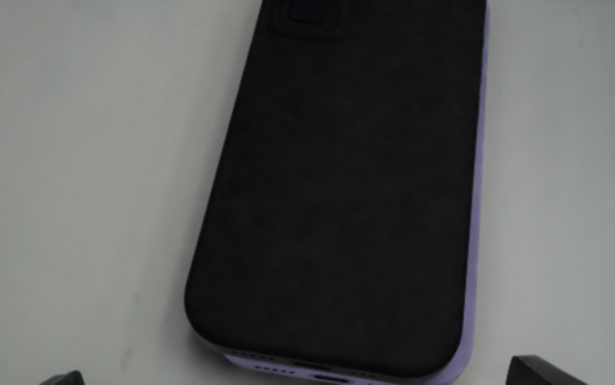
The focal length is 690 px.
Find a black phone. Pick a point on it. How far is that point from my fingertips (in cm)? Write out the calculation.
Where the fingertips would meet: pixel (293, 349), depth ≈ 13.8 cm
Black phone: pixel (348, 177), depth ≈ 20.1 cm
Forward = object depth − fingertip depth = 20.1 − 13.8 = 6.3 cm
Right of the fingertips ≈ 1.5 cm
Down from the fingertips ≈ -3.6 cm
Distance = √(forward² + right² + down²) = √(6.3² + 1.5² + (-3.6)²) = 7.4 cm
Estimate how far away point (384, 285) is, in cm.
18.6
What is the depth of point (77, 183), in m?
0.232
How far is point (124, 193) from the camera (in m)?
0.230
